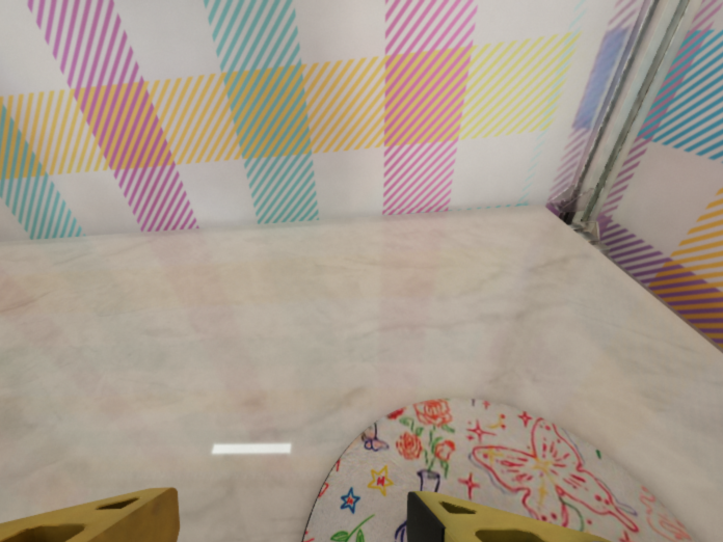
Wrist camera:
point x=273, y=525 L-R distance from jaws	1.8 cm to the left.
point x=365, y=508 sideways distance from gripper	2.7 cm to the right.
point x=273, y=525 vertical offset from gripper line, tool frame	6.9 cm down.
fingertips → point x=117, y=397	20.2 cm.
point x=365, y=508 forward distance from tips along the approach axis	7.1 cm.
